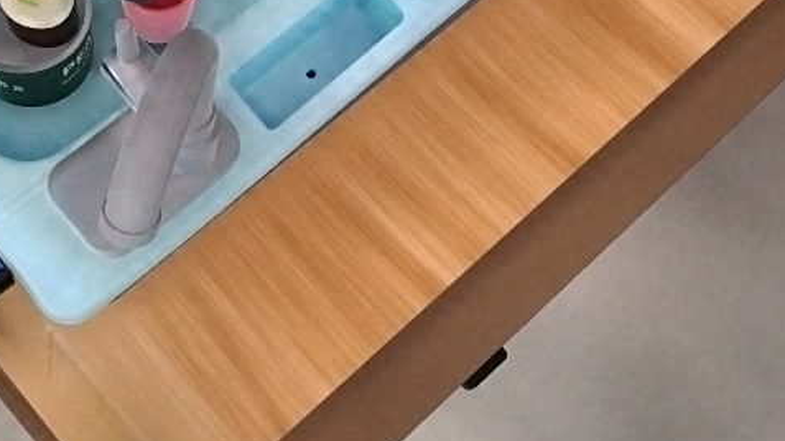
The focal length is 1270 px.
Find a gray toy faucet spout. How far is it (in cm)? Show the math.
Pixel: (181, 74)
Edges: (119, 246), (210, 34)
Span in pixels = sqrt((210 - 119)^2 + (246 - 34)^2) = 231 px
Physical span ≈ 8.4 cm
Distance from the camera = focal length * physical span / span in pixels = 1270 * 8.4 / 231 = 46.2 cm
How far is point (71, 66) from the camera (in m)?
0.638
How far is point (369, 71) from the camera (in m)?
0.634
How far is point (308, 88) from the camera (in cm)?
66.8
